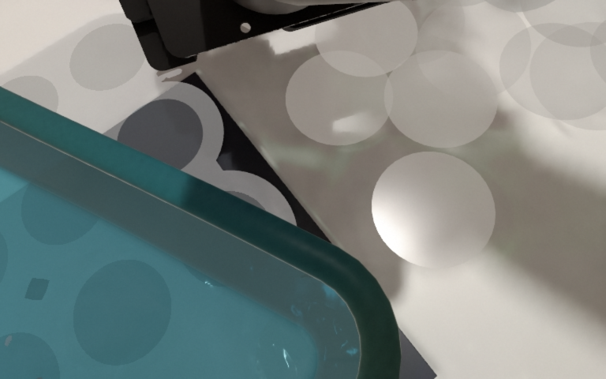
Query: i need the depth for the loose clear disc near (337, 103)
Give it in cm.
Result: About 21.8 centimeters.
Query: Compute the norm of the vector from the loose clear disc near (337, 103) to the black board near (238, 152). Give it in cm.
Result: roughly 6.3 centimeters
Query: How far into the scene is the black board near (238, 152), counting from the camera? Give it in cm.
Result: I'd say 21.3 centimeters.
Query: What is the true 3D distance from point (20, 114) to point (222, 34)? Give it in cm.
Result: Somewhere around 7.6 centimeters.
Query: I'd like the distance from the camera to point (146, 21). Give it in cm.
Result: Roughly 16.4 centimeters from the viewpoint.
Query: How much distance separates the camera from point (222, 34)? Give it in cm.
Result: Around 14.3 centimeters.
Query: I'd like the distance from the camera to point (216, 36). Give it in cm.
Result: Roughly 14.3 centimeters from the viewpoint.
